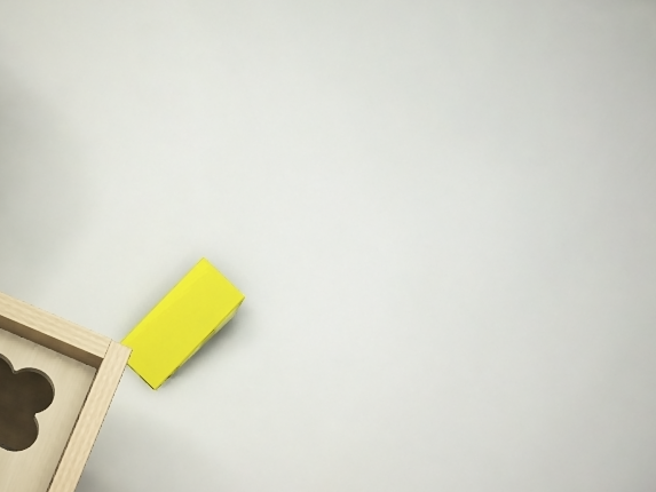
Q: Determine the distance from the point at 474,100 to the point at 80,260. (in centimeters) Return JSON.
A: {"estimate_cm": 24.4}
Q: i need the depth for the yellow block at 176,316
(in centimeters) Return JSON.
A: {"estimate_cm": 104.7}
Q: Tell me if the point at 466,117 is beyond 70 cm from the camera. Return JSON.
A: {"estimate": true}
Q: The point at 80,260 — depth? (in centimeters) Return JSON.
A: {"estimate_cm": 106.2}
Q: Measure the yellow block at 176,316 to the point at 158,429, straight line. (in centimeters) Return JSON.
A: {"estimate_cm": 5.6}
